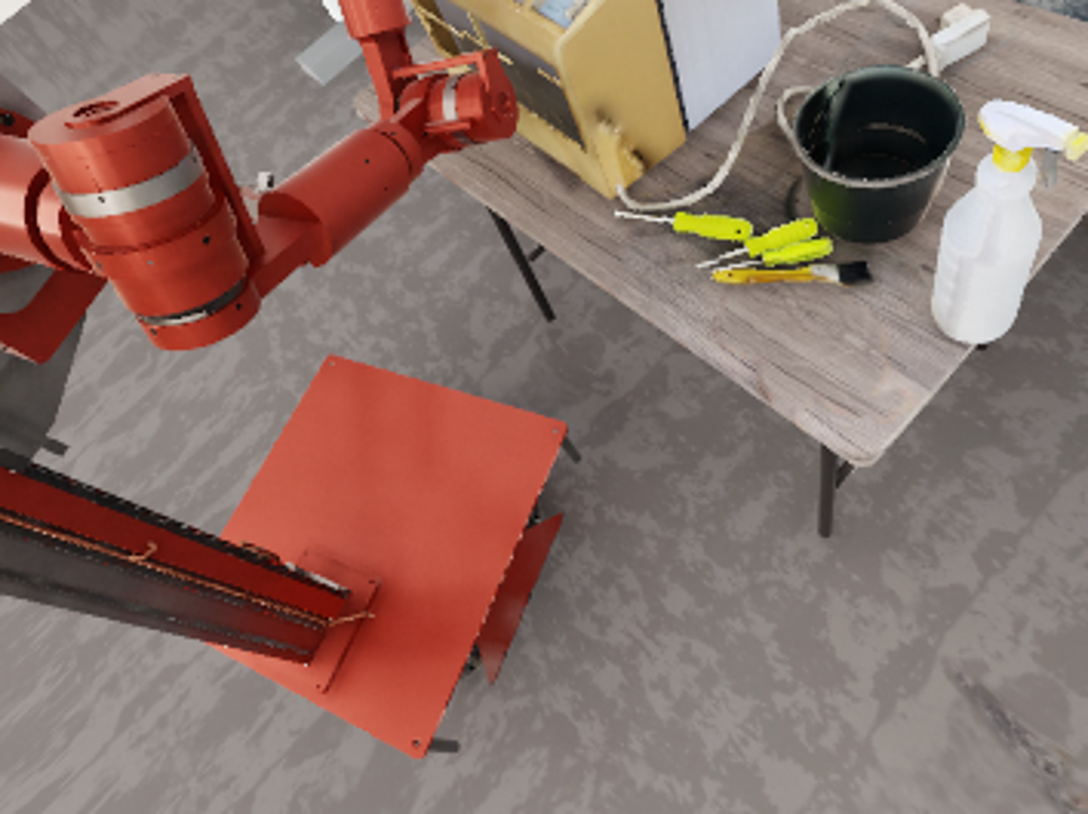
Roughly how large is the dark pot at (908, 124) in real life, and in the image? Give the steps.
True span ≈ 19.0 cm
Opposite edges: (879, 65), (879, 242)
Apparent span = 242 - 65 = 177 px
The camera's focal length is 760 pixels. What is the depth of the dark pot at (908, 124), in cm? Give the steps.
Distance = focal length × true span / apparent span = 760 × 19.0 / 177 = 81.6 cm
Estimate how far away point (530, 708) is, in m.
1.38
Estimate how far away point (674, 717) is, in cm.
130.8
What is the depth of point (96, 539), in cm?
81.2
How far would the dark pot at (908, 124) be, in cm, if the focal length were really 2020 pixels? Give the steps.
Distance = focal length × true span / apparent span = 2020 × 19.0 / 177 = 216.8 cm
